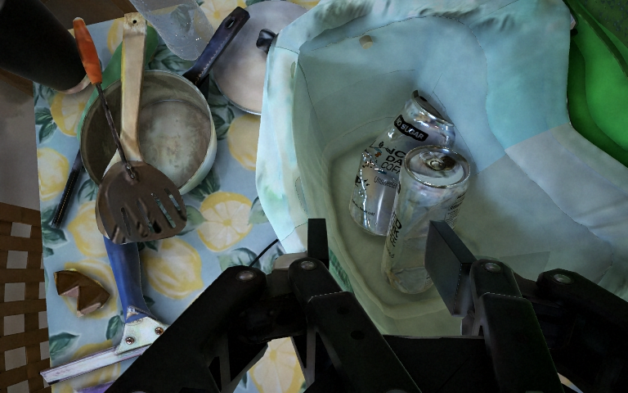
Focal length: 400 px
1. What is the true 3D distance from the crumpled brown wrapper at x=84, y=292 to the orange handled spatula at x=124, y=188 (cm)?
14.1 centimeters.
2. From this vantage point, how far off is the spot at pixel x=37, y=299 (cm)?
70.6 centimeters.
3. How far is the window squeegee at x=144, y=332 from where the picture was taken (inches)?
17.9 inches.
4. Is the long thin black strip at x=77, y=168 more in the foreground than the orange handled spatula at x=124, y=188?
No.
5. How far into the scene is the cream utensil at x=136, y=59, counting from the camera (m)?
0.470 meters.
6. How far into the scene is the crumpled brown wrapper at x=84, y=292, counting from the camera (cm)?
47.3 centimeters.
